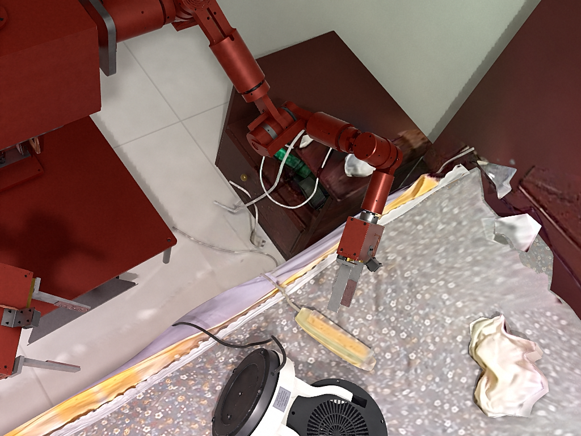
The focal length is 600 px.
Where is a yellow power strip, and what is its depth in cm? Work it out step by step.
Position in the image: (303, 319)
Opposite edges: (298, 313), (373, 366)
Size in the image = √((373 − 298)² + (366 − 313)²) = 92 px
Physical size ≈ 19.9 cm
Distance from the camera = focal length × physical size ÷ size in the image = 600 × 19.9 ÷ 92 = 129.8 cm
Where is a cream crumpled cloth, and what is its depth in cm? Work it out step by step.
Position in the image: (522, 380)
Opposite edges: (503, 316), (513, 416)
Size in the image = √((513 − 503)² + (416 − 316)²) = 100 px
Physical size ≈ 20.2 cm
Distance from the camera = focal length × physical size ÷ size in the image = 600 × 20.2 ÷ 100 = 121.2 cm
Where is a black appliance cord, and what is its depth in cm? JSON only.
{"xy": [257, 343], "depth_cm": 121.5}
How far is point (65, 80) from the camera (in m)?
1.06
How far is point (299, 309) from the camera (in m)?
1.31
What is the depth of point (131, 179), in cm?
167.2
